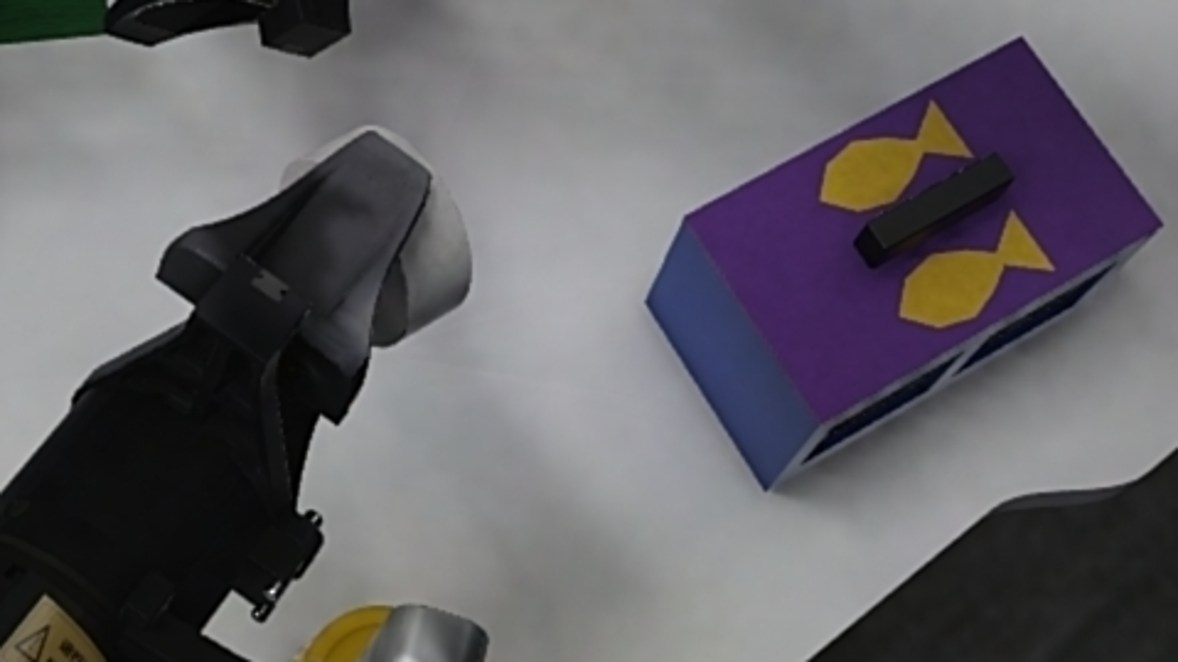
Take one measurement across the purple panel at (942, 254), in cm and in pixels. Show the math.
Actual span ~ 8.4 cm
Opposite edges: (863, 118), (985, 329)
Span in pixels = sqrt((985 - 863)**2 + (329 - 118)**2) = 244 px
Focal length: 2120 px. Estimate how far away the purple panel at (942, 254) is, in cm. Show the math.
Distance = focal length * actual span / span in pixels = 2120 * 8.4 / 244 = 73.0 cm
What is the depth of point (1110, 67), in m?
0.872
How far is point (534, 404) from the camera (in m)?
0.789
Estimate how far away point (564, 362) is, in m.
0.798
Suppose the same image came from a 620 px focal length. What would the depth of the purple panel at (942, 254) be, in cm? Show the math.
Distance = focal length * actual span / span in pixels = 620 * 8.4 / 244 = 21.3 cm
